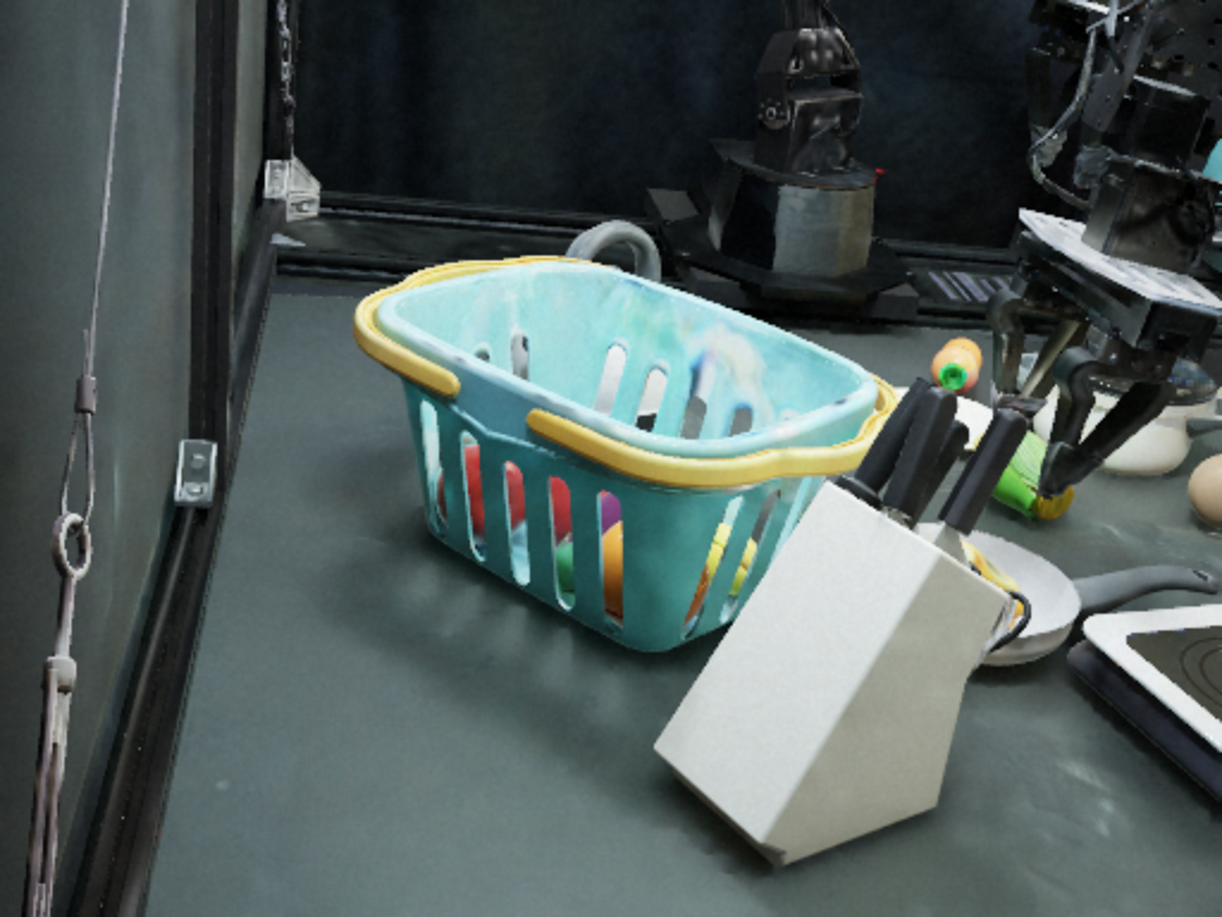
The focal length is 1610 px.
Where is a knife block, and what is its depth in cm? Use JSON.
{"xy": [755, 736], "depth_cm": 66.2}
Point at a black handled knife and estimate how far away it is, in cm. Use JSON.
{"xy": [996, 452], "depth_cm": 64.3}
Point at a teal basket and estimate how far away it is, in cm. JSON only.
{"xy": [416, 316], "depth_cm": 86.2}
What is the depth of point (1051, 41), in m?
1.122
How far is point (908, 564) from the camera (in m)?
0.645
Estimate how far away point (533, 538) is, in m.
0.811
